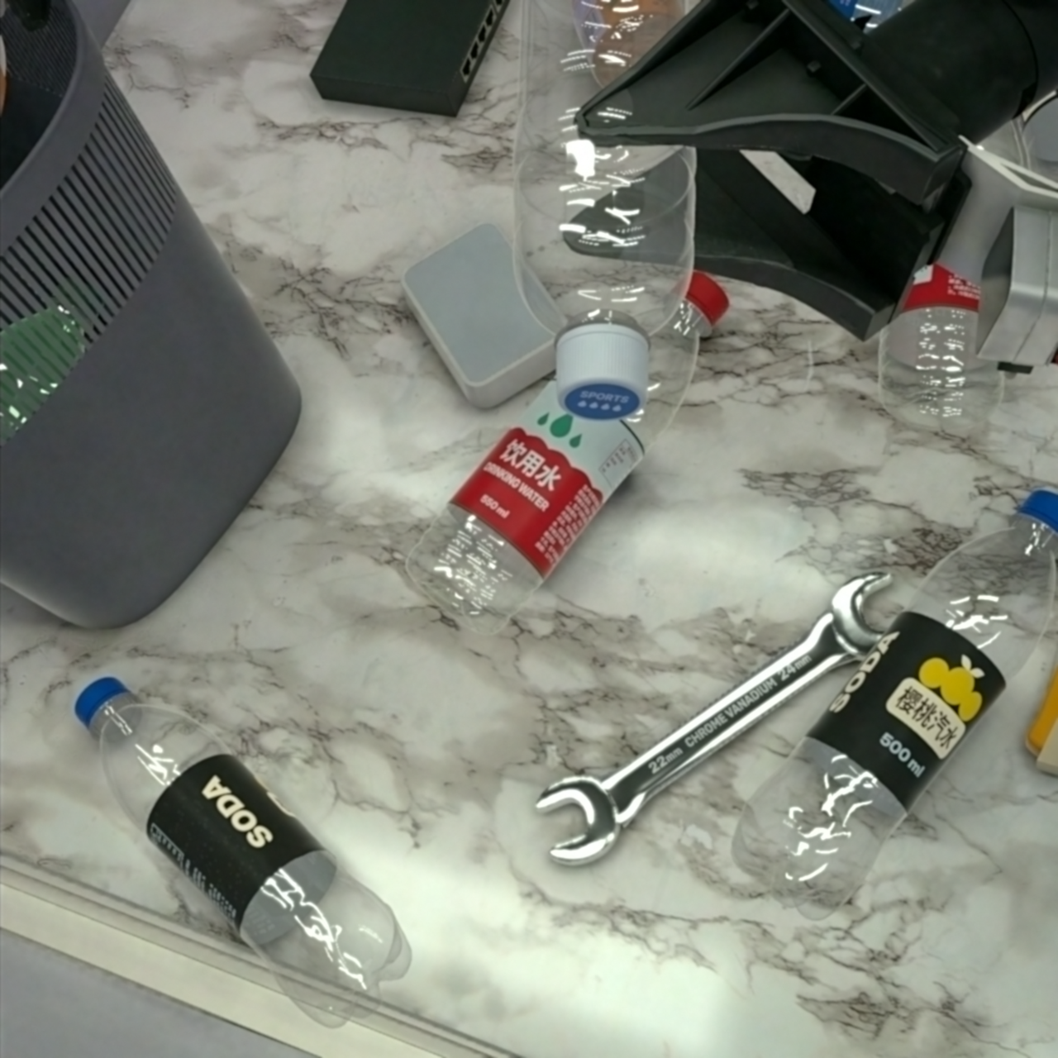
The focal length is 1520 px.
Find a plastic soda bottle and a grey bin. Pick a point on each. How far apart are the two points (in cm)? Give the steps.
Plastic soda bottle: at (241, 828), depth ≈ 74.8 cm
Grey bin: at (214, 374), depth ≈ 81.4 cm
Difference in the image plane ≈ 23.2 cm
Depth difference = 81.4 − 74.8 = 6.6 cm
Total distance = √(difference in the image plane² + depth difference²) = √(23.2² + 6.6²) = 24.1 cm
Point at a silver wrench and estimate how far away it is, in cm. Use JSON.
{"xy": [741, 704], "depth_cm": 76.5}
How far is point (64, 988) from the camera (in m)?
0.437
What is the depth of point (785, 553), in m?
0.802
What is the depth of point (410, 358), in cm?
91.8
